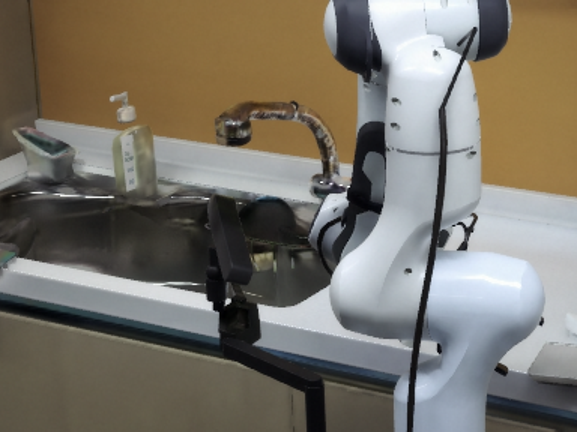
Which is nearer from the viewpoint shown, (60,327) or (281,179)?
(60,327)

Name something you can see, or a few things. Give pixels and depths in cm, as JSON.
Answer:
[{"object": "soap bottle", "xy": [129, 150], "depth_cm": 383.4}, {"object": "sponge holder", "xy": [39, 167], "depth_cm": 399.0}, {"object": "faucet", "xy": [235, 120], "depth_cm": 344.9}]

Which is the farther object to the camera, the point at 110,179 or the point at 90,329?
the point at 110,179

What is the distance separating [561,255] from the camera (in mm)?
3427

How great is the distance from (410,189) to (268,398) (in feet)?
3.17

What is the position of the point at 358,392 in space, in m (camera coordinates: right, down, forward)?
(0.107, 0.270, 3.174)

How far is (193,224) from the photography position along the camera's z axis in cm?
388.6

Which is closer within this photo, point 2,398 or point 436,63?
point 436,63

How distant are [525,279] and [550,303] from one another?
837 millimetres

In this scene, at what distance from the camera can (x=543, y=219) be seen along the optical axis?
3.59 metres

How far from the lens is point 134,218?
153.65 inches

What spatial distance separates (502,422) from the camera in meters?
3.05

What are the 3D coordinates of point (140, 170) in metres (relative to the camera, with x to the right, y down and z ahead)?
(-0.274, -0.085, 3.851)

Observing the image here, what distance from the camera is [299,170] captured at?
3.84m

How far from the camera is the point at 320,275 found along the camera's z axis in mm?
3630

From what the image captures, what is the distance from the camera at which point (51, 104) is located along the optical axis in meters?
4.16

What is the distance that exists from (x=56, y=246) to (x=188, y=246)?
0.26m

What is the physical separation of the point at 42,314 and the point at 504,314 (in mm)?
1309
